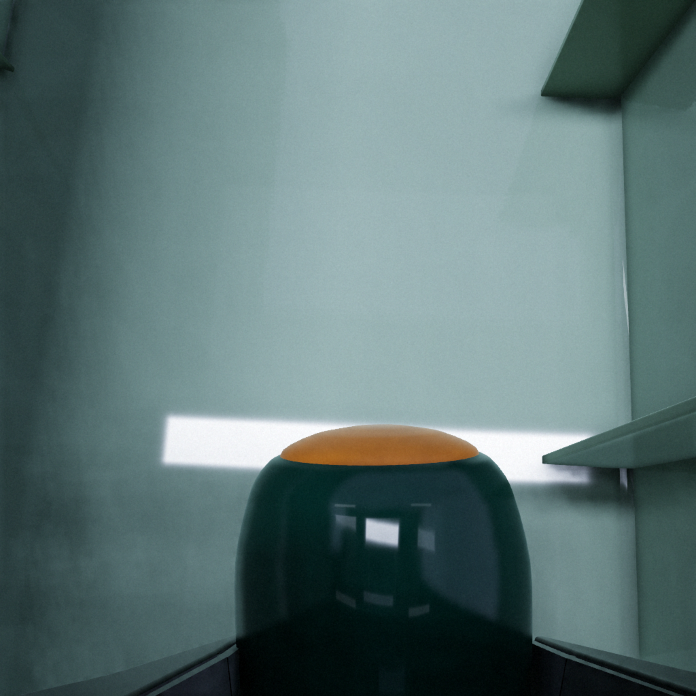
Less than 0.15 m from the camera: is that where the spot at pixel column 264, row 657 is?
Yep
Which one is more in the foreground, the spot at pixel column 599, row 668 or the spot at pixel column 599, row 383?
The spot at pixel column 599, row 668
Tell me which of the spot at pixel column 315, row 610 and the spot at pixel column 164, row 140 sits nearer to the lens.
The spot at pixel column 315, row 610
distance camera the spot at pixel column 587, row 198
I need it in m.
0.21 m
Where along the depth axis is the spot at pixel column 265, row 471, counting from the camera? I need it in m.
0.08 m
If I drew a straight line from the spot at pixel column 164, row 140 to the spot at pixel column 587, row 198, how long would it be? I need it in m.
0.12 m
